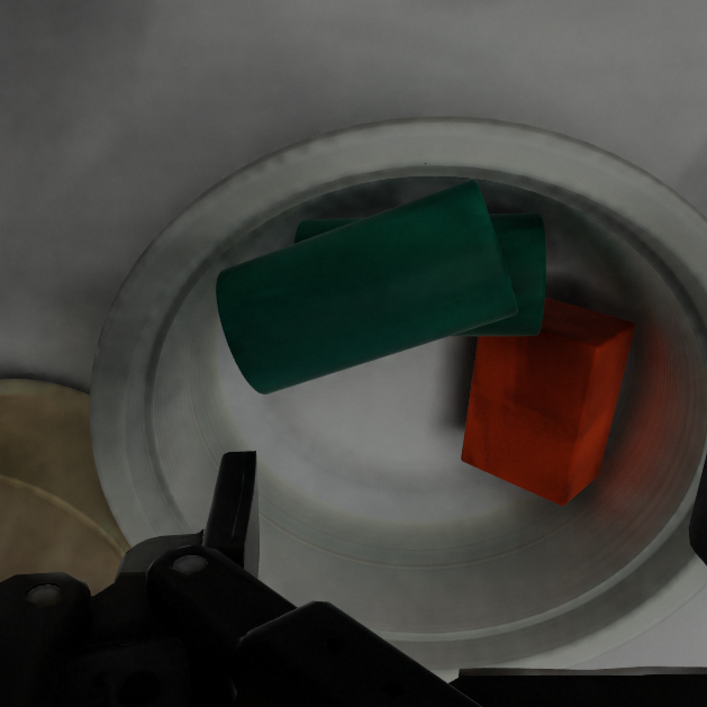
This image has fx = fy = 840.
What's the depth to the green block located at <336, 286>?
about 175 mm
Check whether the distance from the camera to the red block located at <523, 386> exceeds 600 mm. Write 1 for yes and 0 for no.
0
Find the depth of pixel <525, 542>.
about 247 mm
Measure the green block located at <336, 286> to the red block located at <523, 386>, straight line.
about 71 mm
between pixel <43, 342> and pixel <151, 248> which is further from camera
pixel <43, 342>
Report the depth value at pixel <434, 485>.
about 268 mm
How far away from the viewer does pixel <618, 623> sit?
about 216 mm
